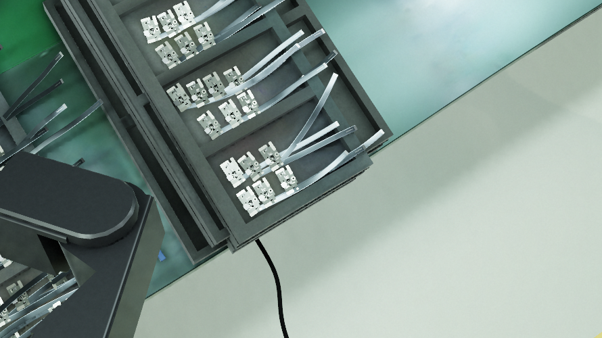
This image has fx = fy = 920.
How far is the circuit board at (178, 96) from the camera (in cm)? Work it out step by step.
Real size ≈ 3.8 cm
Endpoints: (171, 87), (189, 108)
Apparent size = √((189 - 171)² + (108 - 87)²) = 28 px
Depth = focal length · real size / apparent size = 920 · 3.8 / 28 = 124.9 cm
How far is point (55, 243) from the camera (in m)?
0.969
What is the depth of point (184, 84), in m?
1.271
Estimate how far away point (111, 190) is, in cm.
94.0
